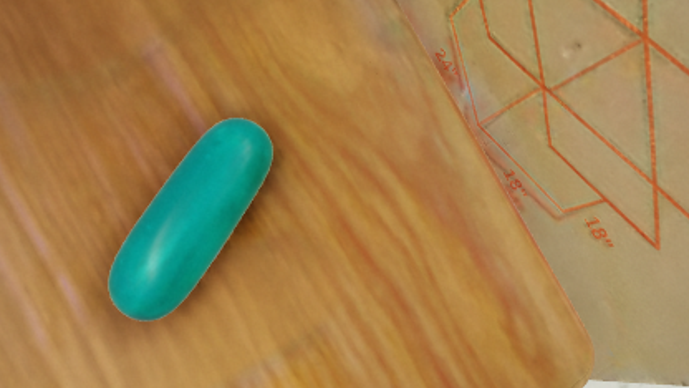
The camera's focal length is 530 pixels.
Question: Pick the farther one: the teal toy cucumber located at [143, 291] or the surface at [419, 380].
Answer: surface at [419, 380]

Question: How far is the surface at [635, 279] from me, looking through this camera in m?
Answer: 0.221

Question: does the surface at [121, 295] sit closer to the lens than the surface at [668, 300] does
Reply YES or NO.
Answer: YES

